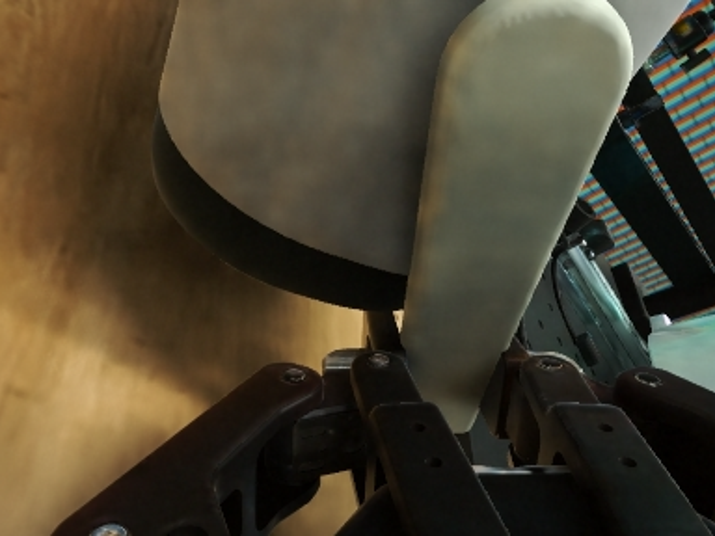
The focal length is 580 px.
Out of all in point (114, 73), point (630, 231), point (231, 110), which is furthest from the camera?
point (630, 231)

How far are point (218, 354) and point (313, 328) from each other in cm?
4.6

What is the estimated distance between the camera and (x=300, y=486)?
0.117 meters

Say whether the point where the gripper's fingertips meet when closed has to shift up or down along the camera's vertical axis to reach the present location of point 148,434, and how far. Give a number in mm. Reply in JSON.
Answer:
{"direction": "down", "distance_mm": 21}

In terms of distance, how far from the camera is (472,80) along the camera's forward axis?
8.6 centimetres

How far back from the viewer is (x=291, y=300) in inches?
7.81

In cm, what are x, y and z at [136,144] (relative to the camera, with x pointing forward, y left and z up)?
(17.1, 6.6, 3.7)

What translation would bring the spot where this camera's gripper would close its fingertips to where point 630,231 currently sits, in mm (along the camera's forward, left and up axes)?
(1299, -666, 110)

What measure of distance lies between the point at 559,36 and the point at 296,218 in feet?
0.179

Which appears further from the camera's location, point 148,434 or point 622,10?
point 148,434

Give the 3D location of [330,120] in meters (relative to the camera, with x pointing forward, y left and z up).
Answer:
(0.098, 0.005, 0.025)

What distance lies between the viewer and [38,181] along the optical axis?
0.140 m

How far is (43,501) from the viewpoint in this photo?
11.2 cm

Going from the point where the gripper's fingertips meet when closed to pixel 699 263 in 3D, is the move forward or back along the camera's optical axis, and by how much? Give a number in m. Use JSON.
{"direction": "forward", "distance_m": 0.410}

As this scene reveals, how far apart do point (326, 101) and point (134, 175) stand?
0.091m

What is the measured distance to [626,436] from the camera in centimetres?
9.3

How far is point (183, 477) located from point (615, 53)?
89 mm

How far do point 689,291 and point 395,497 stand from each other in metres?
0.623

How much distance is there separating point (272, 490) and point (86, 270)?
0.234ft

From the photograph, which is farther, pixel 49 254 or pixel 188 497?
pixel 49 254

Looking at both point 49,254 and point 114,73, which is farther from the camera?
point 114,73

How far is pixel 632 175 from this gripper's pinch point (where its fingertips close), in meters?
0.403

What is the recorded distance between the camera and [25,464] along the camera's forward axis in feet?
0.369

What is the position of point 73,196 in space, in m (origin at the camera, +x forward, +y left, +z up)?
(0.147, 0.073, 0.018)

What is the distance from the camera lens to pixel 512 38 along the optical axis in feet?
0.268

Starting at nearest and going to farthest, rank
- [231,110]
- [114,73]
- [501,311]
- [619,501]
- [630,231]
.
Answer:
[619,501] → [231,110] → [501,311] → [114,73] → [630,231]

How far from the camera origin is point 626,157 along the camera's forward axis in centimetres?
48.2
